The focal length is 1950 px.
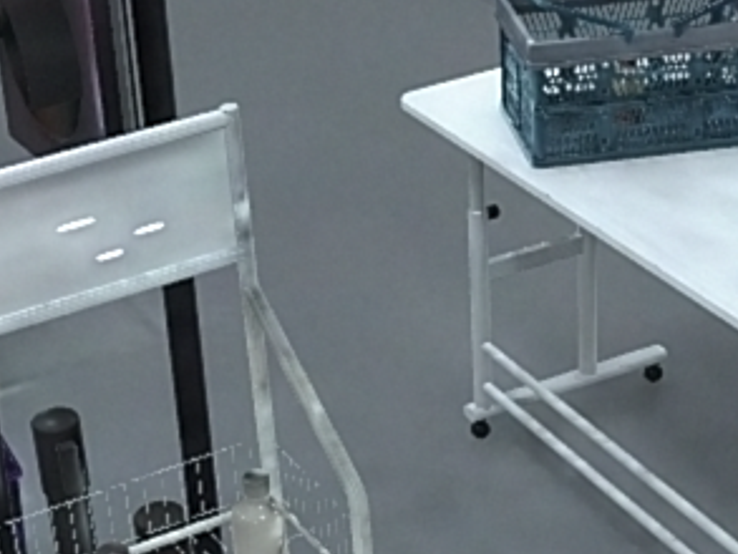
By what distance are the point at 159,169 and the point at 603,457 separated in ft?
6.837

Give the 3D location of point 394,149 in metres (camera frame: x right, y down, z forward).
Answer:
(0.071, -0.361, 5.536)

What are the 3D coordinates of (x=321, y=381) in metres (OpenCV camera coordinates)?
(-0.109, 0.237, 4.417)

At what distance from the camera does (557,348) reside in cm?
448.4

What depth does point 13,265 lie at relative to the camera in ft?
7.023

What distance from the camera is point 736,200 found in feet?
10.981

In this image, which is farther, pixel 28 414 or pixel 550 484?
pixel 28 414

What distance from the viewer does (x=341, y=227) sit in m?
5.112

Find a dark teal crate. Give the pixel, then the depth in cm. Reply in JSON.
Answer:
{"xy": [703, 119], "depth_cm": 351.5}

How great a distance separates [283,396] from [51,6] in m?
1.968

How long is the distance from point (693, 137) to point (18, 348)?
1854 mm

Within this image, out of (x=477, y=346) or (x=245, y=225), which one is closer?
(x=245, y=225)

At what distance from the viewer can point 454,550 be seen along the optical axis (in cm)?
381.4

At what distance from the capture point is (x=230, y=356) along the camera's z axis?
4.545 m

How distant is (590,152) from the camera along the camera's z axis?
3.505 meters

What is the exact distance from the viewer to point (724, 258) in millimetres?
3159

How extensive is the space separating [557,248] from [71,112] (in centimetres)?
167.0

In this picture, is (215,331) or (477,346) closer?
(477,346)
